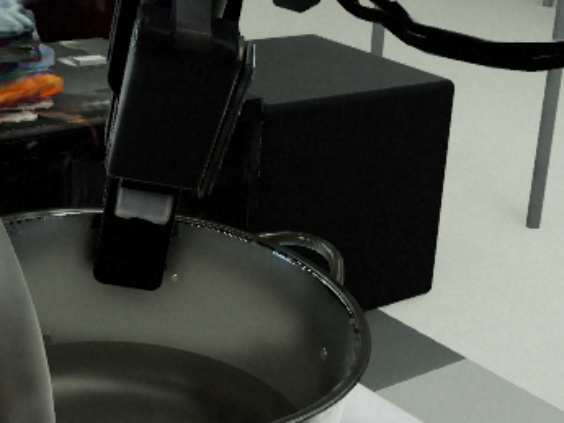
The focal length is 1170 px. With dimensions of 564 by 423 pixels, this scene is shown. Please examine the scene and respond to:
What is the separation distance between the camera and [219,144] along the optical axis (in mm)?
326

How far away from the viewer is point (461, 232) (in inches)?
86.80

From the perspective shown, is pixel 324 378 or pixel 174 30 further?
pixel 324 378

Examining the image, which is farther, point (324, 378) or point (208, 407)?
point (208, 407)

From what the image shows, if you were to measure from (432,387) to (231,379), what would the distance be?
1.274 metres

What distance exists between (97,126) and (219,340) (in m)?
0.843

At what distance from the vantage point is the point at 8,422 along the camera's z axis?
0.136m

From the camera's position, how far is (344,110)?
5.474 feet

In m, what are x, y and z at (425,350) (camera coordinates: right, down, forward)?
(0.215, 0.208, 1.736)

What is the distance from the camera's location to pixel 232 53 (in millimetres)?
301

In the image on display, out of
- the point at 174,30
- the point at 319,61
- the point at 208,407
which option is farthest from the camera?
the point at 319,61

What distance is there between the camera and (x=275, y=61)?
1833 millimetres

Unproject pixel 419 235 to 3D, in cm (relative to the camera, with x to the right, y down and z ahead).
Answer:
(22.0, 3.9, 185.7)

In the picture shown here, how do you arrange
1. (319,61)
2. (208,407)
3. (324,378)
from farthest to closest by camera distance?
(319,61) → (208,407) → (324,378)

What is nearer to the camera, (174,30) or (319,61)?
(174,30)

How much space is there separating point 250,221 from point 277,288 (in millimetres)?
1019

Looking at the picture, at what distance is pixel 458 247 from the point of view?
2133mm

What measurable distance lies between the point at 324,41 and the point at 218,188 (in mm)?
643

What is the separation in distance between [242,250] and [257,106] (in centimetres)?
97.6

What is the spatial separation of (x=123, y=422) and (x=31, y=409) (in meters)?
0.243

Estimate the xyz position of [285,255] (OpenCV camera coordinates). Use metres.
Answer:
(0.001, 0.014, 0.367)

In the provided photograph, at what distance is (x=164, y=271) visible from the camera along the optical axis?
377mm

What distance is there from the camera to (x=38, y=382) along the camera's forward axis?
14.0cm
